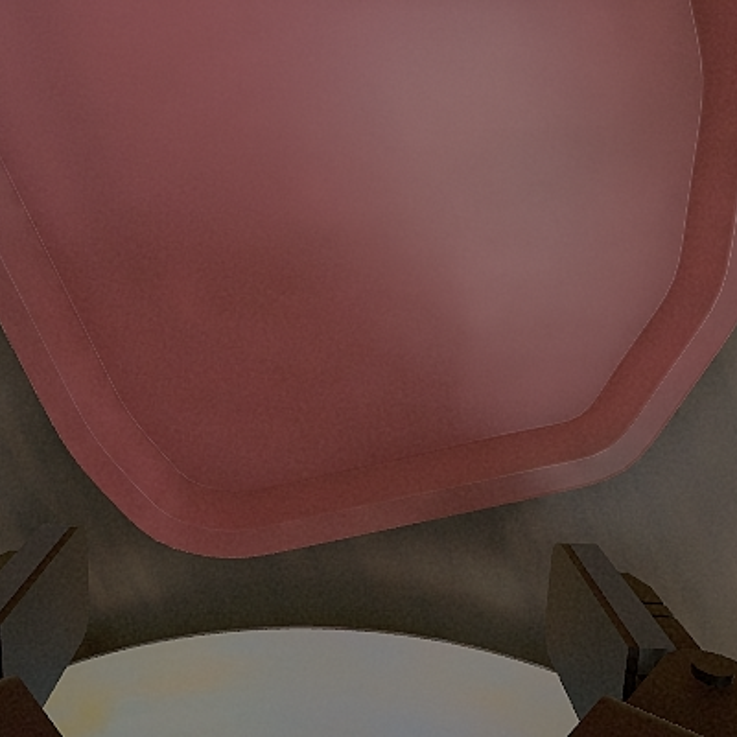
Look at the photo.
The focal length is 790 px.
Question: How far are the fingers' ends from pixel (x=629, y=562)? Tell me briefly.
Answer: About 63 mm.

